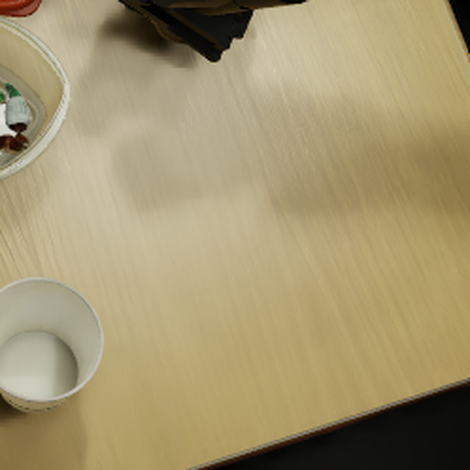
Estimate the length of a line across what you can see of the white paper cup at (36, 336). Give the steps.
Actual size: about 9.2 cm
Endpoints: (2, 287), (76, 392)
Size in the image = sqrt((76 - 2)^2 + (392 - 287)^2) = 128 px
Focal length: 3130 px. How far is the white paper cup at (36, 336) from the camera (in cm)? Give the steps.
Depth = focal length * actual size / size in the image = 3130 * 9.2 / 128 = 225.0 cm
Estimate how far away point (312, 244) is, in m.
2.325
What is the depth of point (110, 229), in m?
2.327
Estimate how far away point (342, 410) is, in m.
2.287
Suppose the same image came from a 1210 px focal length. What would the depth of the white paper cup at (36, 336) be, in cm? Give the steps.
Depth = focal length * actual size / size in the image = 1210 * 9.2 / 128 = 87.0 cm
